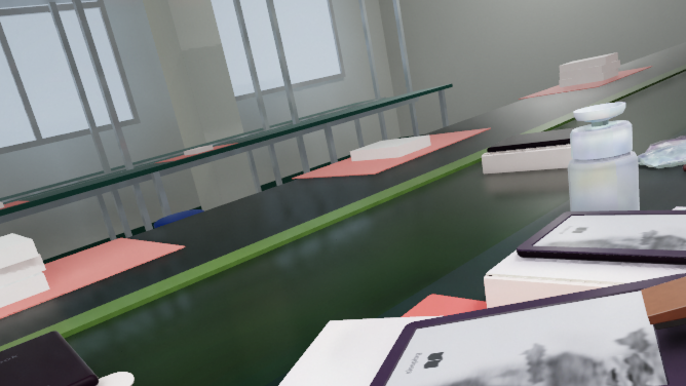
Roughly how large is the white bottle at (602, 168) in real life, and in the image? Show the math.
Real size ≈ 10.1 cm
Edge pixels: (601, 104), (604, 210)
Size in pixels = √((604 − 601)² + (210 − 104)²) = 106 px
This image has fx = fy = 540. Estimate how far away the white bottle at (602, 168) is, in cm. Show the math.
Depth = focal length × real size ÷ size in pixels = 540 × 10.1 ÷ 106 = 51.5 cm
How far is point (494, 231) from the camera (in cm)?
65.1
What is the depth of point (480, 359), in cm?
27.7
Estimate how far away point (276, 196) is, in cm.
124.7
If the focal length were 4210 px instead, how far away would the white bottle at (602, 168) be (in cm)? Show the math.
Depth = focal length × real size ÷ size in pixels = 4210 × 10.1 ÷ 106 = 401.1 cm
